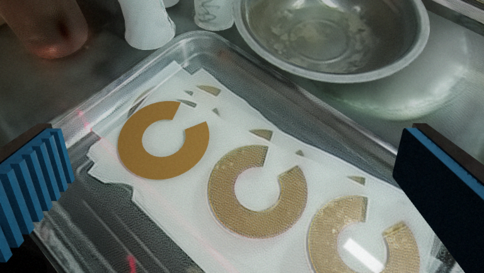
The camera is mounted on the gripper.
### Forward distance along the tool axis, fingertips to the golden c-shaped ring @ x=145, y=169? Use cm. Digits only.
16.8

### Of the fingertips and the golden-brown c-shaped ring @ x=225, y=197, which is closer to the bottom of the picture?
The golden-brown c-shaped ring @ x=225, y=197.

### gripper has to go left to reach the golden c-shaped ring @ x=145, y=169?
Yes.

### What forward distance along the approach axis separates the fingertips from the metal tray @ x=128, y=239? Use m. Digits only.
0.120

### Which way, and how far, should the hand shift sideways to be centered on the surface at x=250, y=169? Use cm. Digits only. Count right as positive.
1.0

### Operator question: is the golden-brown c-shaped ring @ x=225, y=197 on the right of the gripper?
No.

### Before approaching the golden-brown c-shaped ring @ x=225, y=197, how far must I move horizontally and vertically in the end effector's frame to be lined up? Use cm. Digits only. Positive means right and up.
-1.2, -12.5

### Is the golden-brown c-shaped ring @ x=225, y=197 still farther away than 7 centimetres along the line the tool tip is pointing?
Yes.

